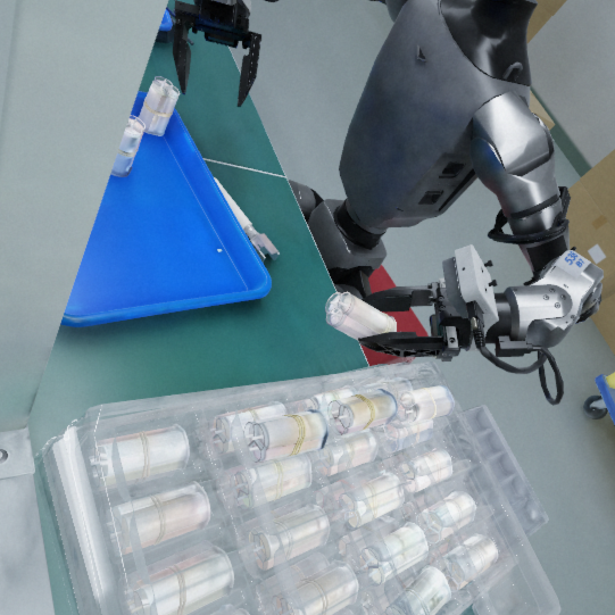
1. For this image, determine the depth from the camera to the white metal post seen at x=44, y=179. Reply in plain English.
Somewhere near 22.4 cm.
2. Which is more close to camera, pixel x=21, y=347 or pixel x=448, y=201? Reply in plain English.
Pixel x=21, y=347, it seems.
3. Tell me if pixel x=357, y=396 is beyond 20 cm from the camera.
yep
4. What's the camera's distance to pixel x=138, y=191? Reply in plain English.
I'd estimate 63.6 cm.
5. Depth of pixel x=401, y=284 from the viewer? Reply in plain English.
It's roughly 218.7 cm from the lens.
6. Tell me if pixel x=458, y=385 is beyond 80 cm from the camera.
yep
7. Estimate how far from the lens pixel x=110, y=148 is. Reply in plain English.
22.0 cm.
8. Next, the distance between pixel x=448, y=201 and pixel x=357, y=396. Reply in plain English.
~37.1 cm
